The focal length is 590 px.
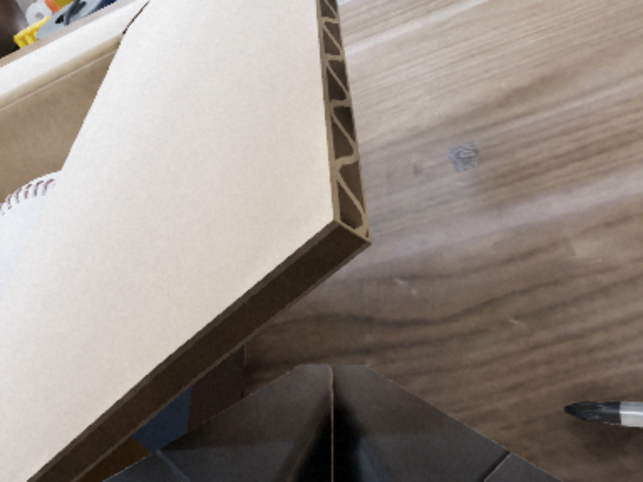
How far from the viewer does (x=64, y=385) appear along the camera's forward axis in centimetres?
4.9

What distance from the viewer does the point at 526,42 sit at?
0.948 ft

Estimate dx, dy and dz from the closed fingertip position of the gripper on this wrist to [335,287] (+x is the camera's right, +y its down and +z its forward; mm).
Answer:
(4, -4, 157)

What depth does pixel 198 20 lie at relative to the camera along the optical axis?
9.3 centimetres

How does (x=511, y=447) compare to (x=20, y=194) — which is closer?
(x=511, y=447)

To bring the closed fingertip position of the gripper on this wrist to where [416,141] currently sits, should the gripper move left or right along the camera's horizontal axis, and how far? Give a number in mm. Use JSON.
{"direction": "right", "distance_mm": 43}

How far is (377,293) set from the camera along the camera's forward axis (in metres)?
0.223

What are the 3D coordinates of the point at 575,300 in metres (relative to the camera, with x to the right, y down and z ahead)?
(0.080, 0.019, 0.185)

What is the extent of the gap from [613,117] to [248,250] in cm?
23.2

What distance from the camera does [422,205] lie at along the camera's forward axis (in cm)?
24.4

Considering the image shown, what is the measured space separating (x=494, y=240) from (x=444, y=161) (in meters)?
0.054

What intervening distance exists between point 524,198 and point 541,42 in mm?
105

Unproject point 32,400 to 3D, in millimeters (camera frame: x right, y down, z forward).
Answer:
(-27, 15, 55)

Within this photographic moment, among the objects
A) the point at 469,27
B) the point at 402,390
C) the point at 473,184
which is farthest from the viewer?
the point at 469,27

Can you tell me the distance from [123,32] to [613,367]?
207mm

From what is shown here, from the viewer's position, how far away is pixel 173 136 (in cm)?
6.6

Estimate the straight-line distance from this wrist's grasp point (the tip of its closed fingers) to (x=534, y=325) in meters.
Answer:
0.127

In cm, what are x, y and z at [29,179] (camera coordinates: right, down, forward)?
(-13.0, -2.7, 26.5)

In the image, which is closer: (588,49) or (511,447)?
(511,447)

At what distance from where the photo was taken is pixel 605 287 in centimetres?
18.4

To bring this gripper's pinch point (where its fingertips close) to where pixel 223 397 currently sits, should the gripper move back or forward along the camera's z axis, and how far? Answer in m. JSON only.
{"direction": "forward", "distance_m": 0.118}

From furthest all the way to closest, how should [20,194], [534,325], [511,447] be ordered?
[20,194] → [534,325] → [511,447]

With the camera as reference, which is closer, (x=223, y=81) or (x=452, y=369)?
(x=223, y=81)

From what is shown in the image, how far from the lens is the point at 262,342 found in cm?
23.2

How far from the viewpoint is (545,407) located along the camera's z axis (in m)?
0.167

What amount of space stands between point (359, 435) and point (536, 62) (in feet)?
0.874

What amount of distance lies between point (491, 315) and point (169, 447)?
0.165 metres
